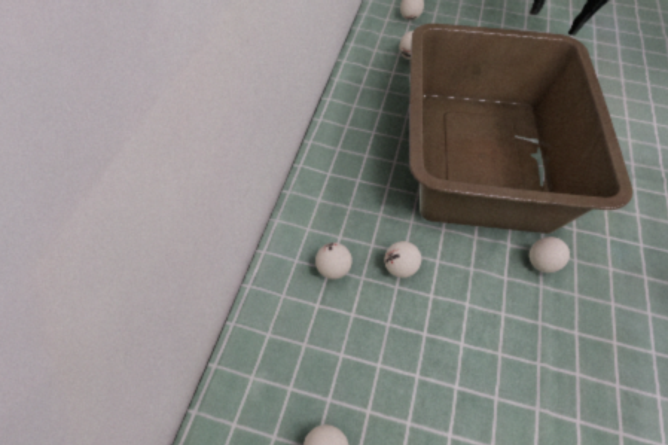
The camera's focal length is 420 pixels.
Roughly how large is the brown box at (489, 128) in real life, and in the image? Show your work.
Actual size ≈ 23.5 cm
Edges: (409, 128), (614, 128)
Apparent size = 614 - 409 = 205 px
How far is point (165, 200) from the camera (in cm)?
27.8
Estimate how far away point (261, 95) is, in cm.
39.9
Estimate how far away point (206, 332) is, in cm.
41.0
